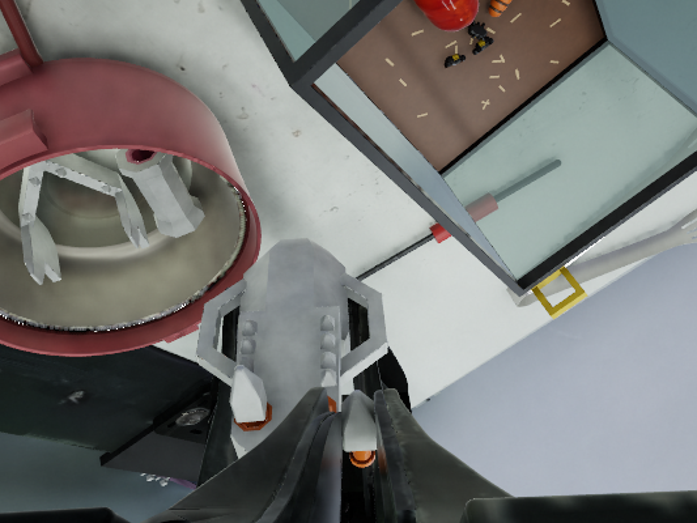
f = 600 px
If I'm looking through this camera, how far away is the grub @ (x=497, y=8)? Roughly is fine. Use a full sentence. The scene depth at the grub @ (x=497, y=8) is 32 cm.
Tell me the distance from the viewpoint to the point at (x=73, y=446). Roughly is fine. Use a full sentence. The depth of the point at (x=73, y=446) is 53 cm.
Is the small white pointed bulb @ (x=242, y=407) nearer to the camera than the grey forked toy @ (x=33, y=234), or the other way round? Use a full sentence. In this photo, of the grey forked toy @ (x=33, y=234) and the small white pointed bulb @ (x=242, y=407), the one closer to the camera is the small white pointed bulb.
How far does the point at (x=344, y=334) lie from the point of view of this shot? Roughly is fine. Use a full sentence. The z-distance from the camera to the point at (x=344, y=334) is 22 cm.
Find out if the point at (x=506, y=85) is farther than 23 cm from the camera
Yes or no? Yes
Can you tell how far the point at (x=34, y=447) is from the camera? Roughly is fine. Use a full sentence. Relative to the camera, the point at (x=34, y=447) sits at a depth of 51 cm.
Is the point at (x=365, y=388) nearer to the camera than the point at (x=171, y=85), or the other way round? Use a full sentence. In this photo, of the point at (x=171, y=85) and the point at (x=365, y=388), the one closer to the camera is the point at (x=365, y=388).
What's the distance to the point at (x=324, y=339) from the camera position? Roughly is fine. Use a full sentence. The distance from the camera to the point at (x=324, y=339) is 20 cm.
